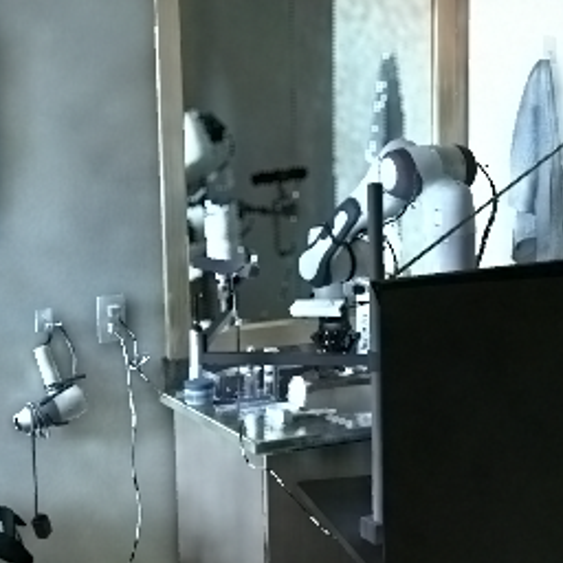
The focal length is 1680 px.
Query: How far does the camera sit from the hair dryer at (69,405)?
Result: 401cm
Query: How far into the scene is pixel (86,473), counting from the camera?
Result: 414cm
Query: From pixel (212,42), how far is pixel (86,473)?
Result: 111cm
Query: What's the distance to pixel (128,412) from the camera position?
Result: 417cm
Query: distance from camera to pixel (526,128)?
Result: 410cm
